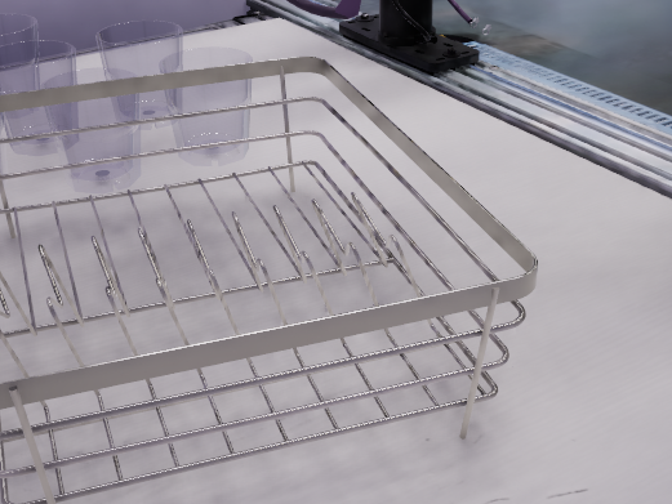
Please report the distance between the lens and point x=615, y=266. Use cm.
I'd estimate 79.4 cm.

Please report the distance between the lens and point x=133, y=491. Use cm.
I'd estimate 58.9 cm.

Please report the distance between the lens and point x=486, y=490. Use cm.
I'd estimate 58.0 cm.

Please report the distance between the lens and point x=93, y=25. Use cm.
I'd estimate 139.0 cm.

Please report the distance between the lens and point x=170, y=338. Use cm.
I'd estimate 72.5 cm.

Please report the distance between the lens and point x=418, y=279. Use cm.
I'd estimate 78.6 cm.

